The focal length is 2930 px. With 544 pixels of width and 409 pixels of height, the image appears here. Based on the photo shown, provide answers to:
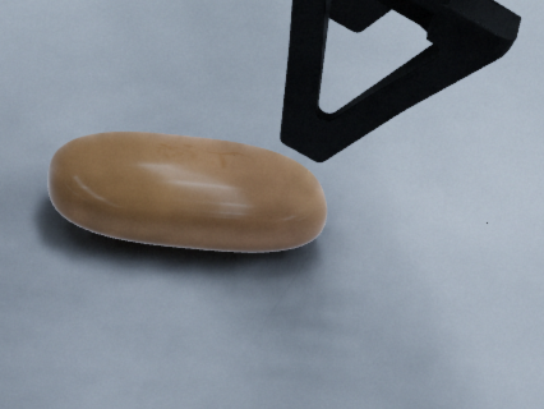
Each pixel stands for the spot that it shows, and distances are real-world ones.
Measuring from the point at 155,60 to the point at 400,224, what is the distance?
0.140 meters

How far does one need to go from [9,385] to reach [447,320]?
0.150 meters

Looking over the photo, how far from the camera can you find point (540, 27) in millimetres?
1149

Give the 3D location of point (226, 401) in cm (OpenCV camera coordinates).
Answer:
(-1.3, 5.8, 86.3)

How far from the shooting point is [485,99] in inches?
42.56

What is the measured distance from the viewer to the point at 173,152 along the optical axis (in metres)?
0.947

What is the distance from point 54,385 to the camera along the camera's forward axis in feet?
2.818

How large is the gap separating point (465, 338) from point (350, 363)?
4.4cm

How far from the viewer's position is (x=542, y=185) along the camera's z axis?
102.1 centimetres

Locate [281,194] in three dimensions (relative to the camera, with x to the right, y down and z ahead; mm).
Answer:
(3, -3, 939)

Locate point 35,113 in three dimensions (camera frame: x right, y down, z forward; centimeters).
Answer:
(-8.3, -3.2, 102.2)

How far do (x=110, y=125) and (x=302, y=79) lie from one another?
0.187m

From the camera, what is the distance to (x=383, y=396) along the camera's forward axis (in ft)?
2.878

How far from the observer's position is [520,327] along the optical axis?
92.7 cm

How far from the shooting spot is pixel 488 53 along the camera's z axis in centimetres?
81.5

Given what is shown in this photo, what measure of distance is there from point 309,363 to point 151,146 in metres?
0.103

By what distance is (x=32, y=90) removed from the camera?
103.8 cm
